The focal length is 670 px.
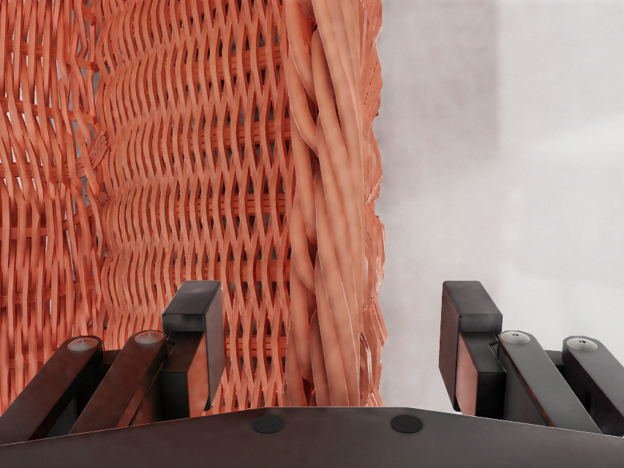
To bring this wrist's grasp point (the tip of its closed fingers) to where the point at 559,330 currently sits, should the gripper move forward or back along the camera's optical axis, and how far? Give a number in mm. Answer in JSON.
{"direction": "forward", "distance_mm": 42}

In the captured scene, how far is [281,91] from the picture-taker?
217mm

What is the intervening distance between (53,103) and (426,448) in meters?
0.239

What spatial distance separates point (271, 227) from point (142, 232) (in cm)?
6.3

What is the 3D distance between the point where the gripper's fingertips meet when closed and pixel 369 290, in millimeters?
14

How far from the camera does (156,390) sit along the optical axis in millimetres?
102

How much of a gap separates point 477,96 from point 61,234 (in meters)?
0.171

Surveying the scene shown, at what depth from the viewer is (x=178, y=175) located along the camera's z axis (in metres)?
0.242

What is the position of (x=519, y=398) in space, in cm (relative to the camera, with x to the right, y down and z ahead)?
(3.0, 2.4, 9.6)

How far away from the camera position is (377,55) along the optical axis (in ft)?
0.545

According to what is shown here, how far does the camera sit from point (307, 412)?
3.17 inches

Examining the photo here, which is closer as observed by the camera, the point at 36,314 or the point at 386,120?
the point at 386,120

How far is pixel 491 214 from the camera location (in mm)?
185

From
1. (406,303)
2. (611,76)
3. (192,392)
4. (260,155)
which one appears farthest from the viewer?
(260,155)

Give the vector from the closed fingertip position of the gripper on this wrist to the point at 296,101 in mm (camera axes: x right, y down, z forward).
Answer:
(-7, -44, -8)

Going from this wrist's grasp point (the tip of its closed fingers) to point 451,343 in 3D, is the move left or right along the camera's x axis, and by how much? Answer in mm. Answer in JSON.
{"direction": "right", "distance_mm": 21}

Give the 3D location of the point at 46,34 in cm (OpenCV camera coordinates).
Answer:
(-10.5, -7.9, 27.0)

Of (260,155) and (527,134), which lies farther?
(260,155)

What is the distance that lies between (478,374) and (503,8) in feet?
0.389

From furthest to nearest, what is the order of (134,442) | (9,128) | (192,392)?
1. (9,128)
2. (192,392)
3. (134,442)

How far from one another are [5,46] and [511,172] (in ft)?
0.649

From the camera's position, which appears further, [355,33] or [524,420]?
[355,33]

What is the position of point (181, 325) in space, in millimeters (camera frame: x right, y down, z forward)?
(-23, 16, 118)

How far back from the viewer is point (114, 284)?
0.269 metres

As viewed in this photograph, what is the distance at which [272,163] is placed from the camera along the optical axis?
220 mm

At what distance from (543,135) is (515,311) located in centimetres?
4.8

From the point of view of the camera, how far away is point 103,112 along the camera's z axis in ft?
0.905
